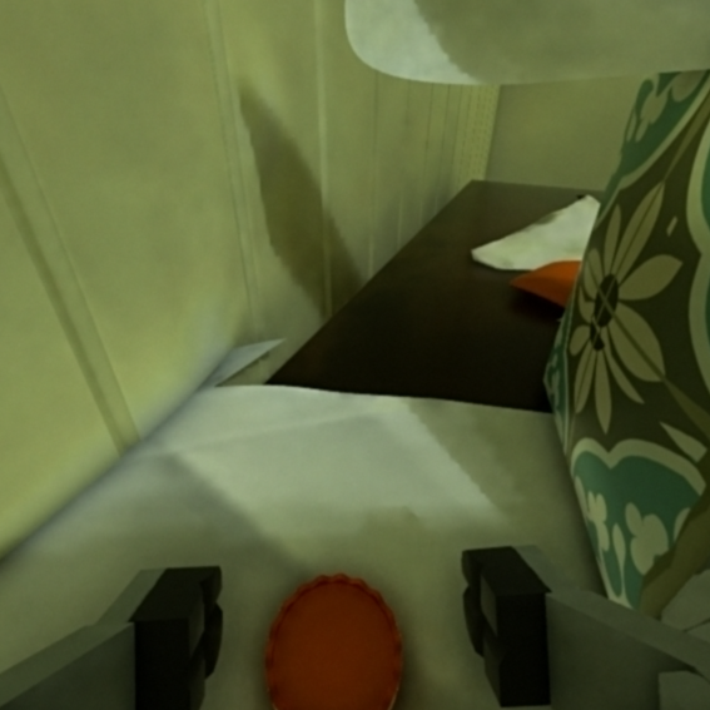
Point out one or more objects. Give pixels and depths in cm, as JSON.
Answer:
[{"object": "orange disc", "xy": [344, 656], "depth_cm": 9.8}]

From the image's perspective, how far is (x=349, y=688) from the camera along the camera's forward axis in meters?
0.09

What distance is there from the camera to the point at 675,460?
0.272 ft

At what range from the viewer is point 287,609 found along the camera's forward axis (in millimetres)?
104

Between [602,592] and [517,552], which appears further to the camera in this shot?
[602,592]

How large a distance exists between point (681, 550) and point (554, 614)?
39 millimetres

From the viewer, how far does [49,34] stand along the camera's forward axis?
0.09m

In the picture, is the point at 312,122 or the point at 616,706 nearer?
the point at 616,706

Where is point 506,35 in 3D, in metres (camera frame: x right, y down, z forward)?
(0.036, -0.077, 0.084)

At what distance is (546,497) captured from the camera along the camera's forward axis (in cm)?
13.8

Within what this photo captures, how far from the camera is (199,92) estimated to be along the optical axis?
133 millimetres

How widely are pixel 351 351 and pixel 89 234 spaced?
12.9 cm

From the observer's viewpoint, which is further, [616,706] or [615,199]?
[615,199]

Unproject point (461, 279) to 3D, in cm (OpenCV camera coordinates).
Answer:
(8.2, -6.2, 28.7)

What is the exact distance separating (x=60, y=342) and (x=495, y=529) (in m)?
0.15

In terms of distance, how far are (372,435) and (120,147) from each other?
0.437 ft

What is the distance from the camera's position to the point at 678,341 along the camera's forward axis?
0.266ft

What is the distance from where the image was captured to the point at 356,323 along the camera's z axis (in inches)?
9.19
